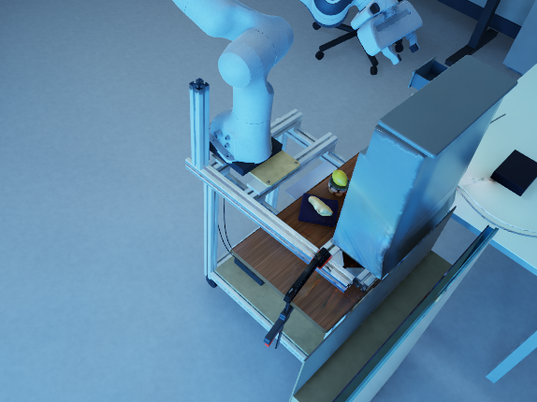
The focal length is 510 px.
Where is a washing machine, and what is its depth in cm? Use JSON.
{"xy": [433, 145], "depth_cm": 100.9}
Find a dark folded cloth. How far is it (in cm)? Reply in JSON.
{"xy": [305, 213], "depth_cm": 148.6}
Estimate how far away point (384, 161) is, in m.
1.08
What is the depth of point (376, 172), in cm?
111.4
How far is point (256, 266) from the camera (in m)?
1.36
